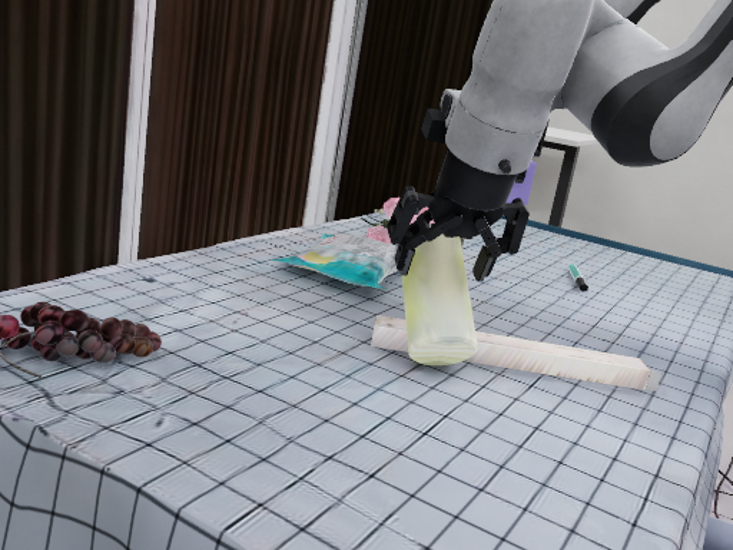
the surface at x=113, y=414 vs the yellow green cylinder at pixel x=451, y=340 nearer camera = surface at x=113, y=414
the long white cardboard box at pixel x=540, y=351 vs the snack bag at pixel x=322, y=258 nearer camera = long white cardboard box
the surface at x=321, y=546 vs the surface at x=397, y=163 nearer camera = surface at x=321, y=546
the surface at x=90, y=108 vs the surface at x=576, y=90 nearer camera = surface at x=576, y=90
